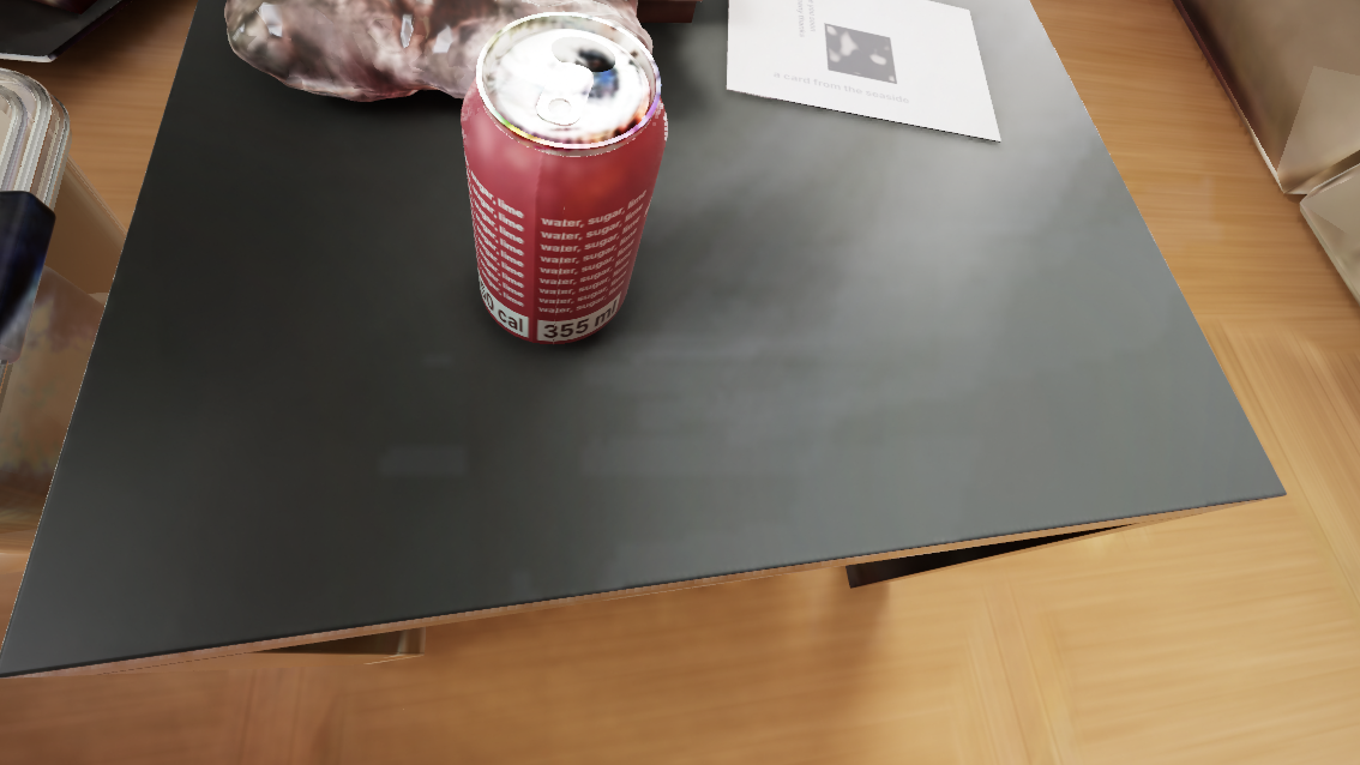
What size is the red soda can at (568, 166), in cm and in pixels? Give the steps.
Physical size ≈ 12.3 cm
Edges: (551, 12), (588, 335)
Size in the image = √((588 − 551)² + (335 − 12)²) = 325 px
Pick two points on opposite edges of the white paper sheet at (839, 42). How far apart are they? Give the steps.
Physical size ≈ 18.4 cm
Edges: (728, 21), (983, 71)
Size in the image = √((983 − 728)² + (71 − 21)²) = 260 px
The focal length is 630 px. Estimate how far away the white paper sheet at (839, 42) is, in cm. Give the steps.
Depth = focal length × physical size ÷ size in the image = 630 × 18.4 ÷ 260 = 44.6 cm
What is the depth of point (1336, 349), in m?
1.08
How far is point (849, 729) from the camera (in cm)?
66.0
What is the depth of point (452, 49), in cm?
29.1
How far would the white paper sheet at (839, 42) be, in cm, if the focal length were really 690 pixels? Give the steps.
Depth = focal length × physical size ÷ size in the image = 690 × 18.4 ÷ 260 = 48.8 cm
